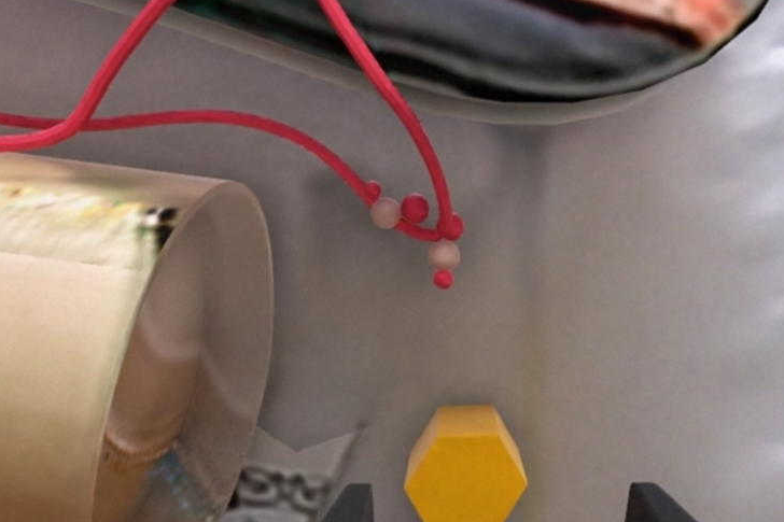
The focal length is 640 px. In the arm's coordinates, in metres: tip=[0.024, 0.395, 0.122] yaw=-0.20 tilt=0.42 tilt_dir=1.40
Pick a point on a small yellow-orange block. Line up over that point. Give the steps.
Small yellow-orange block: at (476, 494)
Going straight down, the gripper lands at: (487, 437)
Offset right in the picture ≈ -0.002 m
Offset up in the picture ≈ -0.010 m
Picture right, in the arm's axes = (cos(yaw), sin(yaw)) = (cos(-0.20), sin(-0.20)) = (0.980, -0.199)
Picture up, in the arm's axes = (-sin(yaw), cos(yaw)) = (0.199, 0.980)
Move = offset right · picture right + offset up · picture up = -0.002 · (0.980, -0.199) + (-0.010) · (0.199, 0.980) = (-0.004, -0.009) m
New position = tip + move = (0.024, 0.395) + (-0.004, -0.009) = (0.020, 0.386) m
Distance to move = √((-0.004)² + (-0.009)²) = 0.010 m
Lined up to begin with (within 0.02 m)? 0.010 < 0.02, so yes
